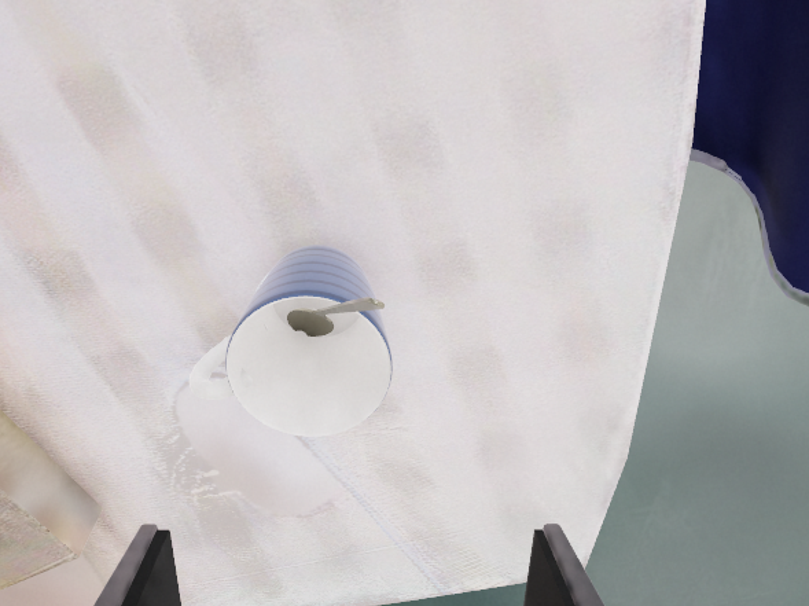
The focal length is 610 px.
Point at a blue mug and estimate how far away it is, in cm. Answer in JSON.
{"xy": [357, 375], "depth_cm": 33.4}
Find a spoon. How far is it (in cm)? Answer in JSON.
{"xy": [309, 326], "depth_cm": 36.8}
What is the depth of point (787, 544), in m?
1.579
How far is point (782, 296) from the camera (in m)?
1.214
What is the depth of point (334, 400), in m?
0.328
